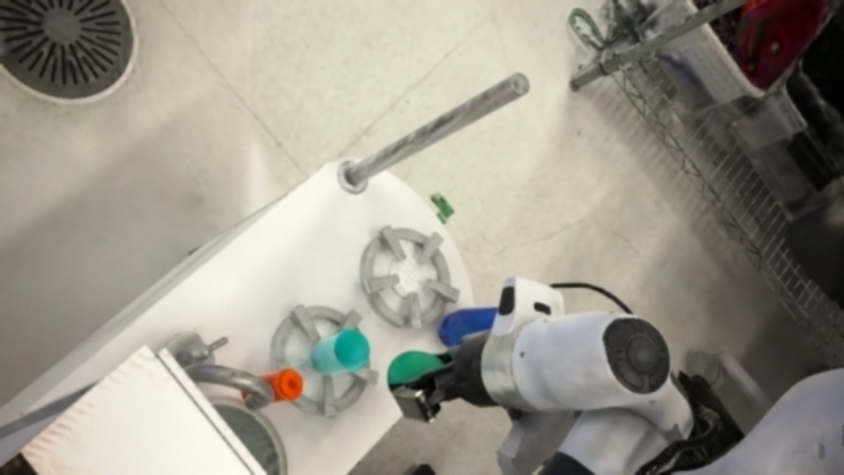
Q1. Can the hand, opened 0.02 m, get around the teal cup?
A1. Nope.

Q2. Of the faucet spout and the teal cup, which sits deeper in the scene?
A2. The teal cup.

